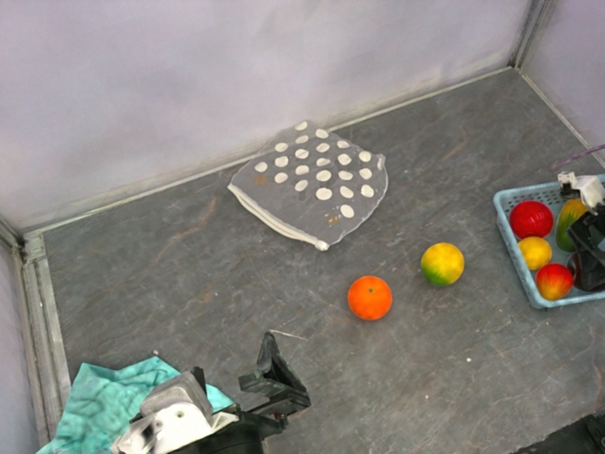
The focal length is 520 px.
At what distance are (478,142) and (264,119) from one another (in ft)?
1.522

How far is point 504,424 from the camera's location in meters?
0.841

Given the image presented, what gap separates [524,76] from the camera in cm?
128.6

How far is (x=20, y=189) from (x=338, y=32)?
0.678 m

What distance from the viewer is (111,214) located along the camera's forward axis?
1.071 meters

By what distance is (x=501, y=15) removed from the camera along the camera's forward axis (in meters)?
1.146

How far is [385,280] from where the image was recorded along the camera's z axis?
38.40 inches

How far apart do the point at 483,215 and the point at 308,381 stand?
1.559 feet

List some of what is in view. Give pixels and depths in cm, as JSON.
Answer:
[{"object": "clear zip top bag", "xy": [298, 166], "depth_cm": 108.5}, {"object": "orange fruit", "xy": [371, 294], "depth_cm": 89.1}]

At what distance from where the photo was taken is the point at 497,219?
1005 millimetres

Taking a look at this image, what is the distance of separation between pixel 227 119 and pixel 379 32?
0.351 metres

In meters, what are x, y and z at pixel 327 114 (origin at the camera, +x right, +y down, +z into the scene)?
(0.056, -0.253, 1.185)

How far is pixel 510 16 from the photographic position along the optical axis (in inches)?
45.71

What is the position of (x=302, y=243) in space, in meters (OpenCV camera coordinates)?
(0.001, 0.032, 1.022)

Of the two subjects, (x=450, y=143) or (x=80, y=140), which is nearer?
(x=80, y=140)

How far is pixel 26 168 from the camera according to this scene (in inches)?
38.01

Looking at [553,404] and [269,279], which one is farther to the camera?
[269,279]
